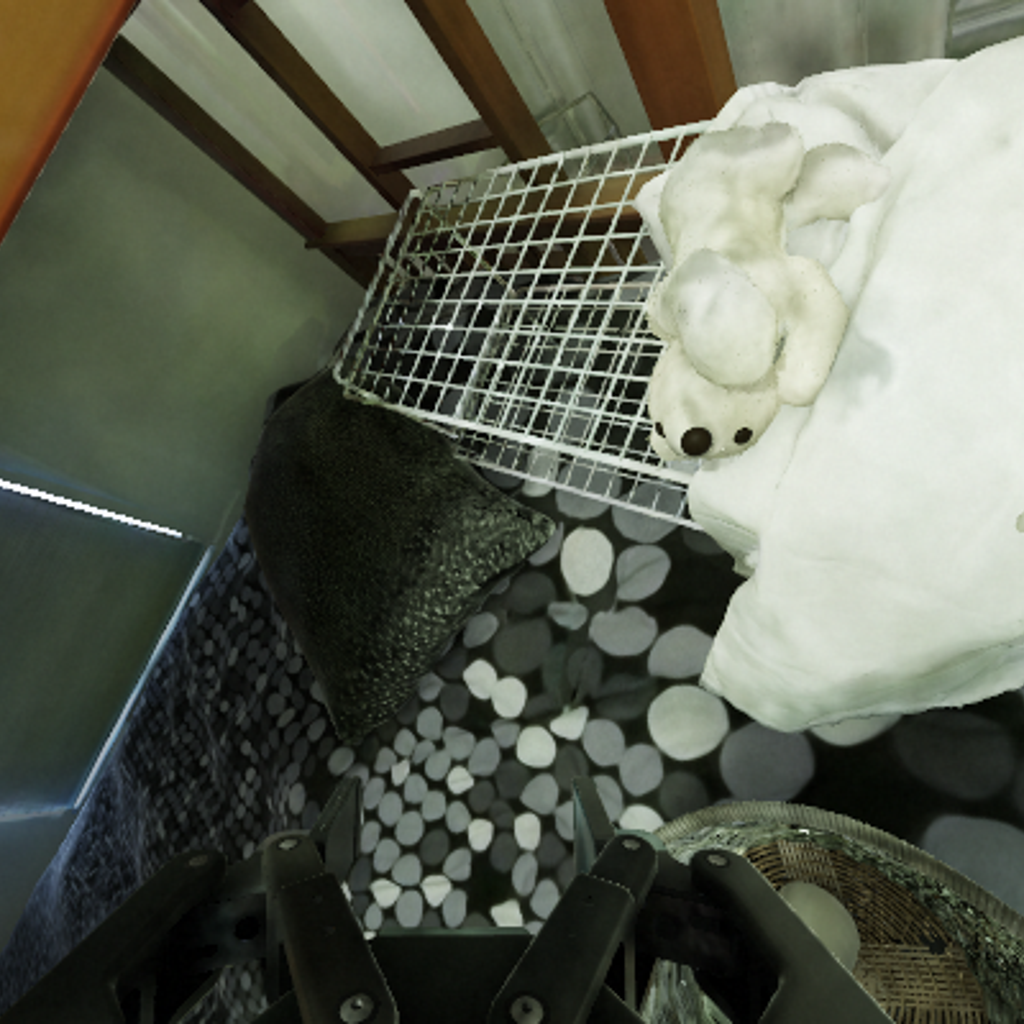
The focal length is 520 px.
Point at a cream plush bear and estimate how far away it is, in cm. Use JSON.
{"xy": [741, 167], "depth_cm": 26.8}
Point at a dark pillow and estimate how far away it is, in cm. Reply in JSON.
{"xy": [421, 559], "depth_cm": 74.5}
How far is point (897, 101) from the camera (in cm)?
27.8
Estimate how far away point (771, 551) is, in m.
0.274
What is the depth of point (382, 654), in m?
0.753
